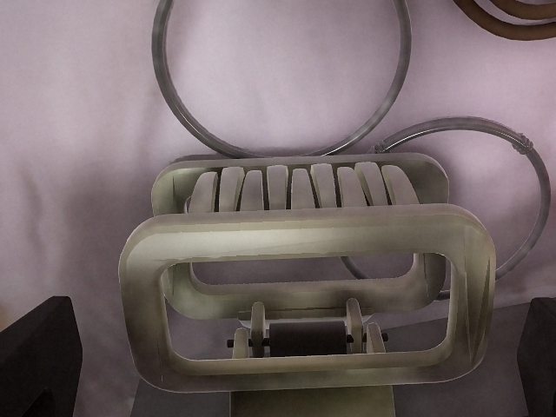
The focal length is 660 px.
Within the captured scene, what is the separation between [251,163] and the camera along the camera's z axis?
0.405ft

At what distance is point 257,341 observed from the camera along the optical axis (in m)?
0.12

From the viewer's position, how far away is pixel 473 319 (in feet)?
0.35

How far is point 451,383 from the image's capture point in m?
0.13

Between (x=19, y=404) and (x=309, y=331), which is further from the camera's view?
(x=309, y=331)

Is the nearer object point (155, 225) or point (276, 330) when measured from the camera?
point (155, 225)

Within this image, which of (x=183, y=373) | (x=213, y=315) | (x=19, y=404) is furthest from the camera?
(x=213, y=315)

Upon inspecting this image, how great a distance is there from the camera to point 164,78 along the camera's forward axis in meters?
0.12

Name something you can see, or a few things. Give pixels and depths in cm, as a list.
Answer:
- silver bangle (173, 102): 12.0 cm
- flower hair tie (493, 27): 11.4 cm

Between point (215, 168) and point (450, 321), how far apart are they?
50 millimetres

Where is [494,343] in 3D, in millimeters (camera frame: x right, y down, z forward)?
(46, 29, 140)

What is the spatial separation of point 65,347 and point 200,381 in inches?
0.88

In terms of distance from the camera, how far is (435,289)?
0.437 feet

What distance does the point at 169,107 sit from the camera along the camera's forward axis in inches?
4.76

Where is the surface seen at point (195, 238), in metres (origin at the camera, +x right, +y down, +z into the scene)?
(-0.012, 0.004, 0.099)

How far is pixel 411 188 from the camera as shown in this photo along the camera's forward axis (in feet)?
0.35
